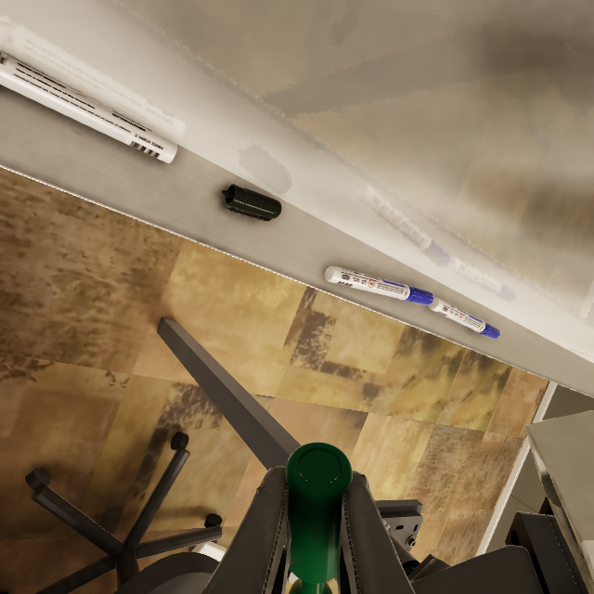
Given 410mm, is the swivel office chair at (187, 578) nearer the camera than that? No.
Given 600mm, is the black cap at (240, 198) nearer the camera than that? Yes.
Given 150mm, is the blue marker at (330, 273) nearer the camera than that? No.
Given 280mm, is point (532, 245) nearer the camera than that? Yes.
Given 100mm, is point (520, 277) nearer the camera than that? No.
